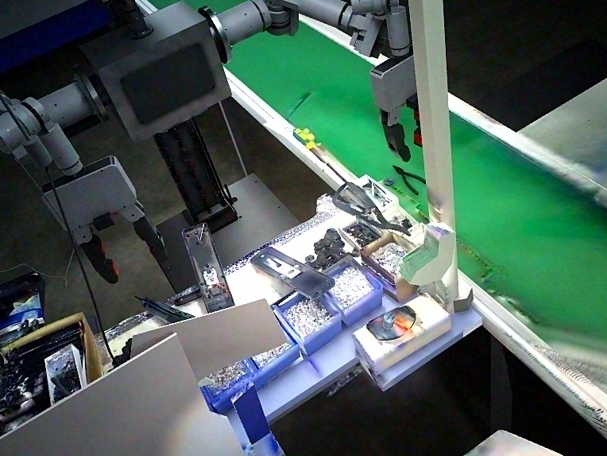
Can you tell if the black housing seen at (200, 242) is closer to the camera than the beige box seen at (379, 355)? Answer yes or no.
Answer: no
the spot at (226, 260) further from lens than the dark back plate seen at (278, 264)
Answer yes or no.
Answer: yes
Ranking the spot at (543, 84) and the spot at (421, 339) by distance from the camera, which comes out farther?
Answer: spot at (543, 84)
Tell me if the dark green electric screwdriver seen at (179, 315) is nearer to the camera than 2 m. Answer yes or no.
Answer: yes
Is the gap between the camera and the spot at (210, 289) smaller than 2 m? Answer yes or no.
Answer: yes
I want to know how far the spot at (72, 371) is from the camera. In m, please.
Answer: 1.48
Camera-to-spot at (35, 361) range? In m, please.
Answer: 1.54
